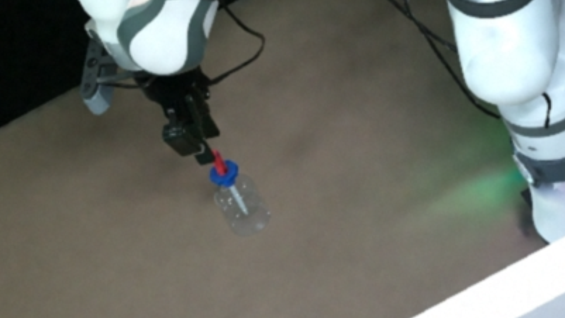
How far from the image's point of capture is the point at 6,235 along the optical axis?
3414mm

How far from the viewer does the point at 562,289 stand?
1352 mm

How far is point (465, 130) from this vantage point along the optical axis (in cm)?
324.4

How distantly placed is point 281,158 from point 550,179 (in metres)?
0.479

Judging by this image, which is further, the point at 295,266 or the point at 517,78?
the point at 295,266

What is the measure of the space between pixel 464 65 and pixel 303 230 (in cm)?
51.7

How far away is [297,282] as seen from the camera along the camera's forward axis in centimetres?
316.9

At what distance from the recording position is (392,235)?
316.6 cm

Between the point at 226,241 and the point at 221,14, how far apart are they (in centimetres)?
42.7

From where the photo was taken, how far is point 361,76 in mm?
3378

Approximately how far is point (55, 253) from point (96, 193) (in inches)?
4.14

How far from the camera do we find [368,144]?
3288mm

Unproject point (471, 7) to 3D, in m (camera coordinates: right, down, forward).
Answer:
(0.200, -0.161, 2.749)

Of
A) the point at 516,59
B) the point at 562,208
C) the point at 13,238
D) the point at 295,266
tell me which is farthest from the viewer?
the point at 13,238

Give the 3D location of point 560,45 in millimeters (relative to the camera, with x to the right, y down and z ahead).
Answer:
(310, -127, 2895)

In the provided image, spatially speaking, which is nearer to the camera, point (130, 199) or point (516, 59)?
point (516, 59)

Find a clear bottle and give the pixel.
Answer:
[243, 192]

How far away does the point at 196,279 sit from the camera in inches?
127.34
